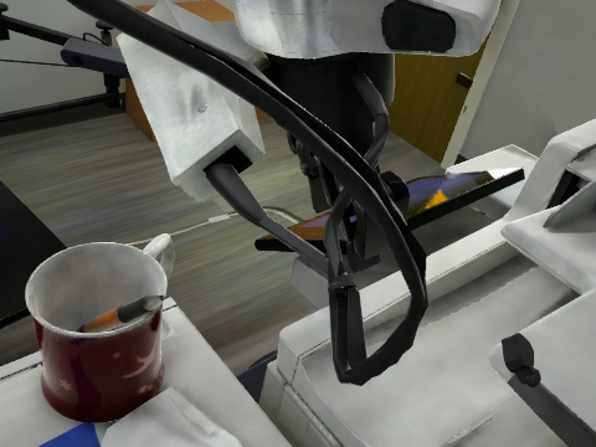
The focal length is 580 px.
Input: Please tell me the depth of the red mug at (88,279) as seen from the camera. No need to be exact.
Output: ~17 inches
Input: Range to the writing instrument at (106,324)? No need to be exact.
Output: ~16 inches
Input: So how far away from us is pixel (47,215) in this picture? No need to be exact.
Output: ~82 inches
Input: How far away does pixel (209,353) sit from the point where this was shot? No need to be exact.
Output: ~19 inches
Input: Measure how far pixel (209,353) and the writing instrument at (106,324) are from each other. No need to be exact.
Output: ~4 inches
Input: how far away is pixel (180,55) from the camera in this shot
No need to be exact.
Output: ~5 inches
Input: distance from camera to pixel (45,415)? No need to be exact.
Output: ~16 inches
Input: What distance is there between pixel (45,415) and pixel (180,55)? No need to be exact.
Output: ~15 inches
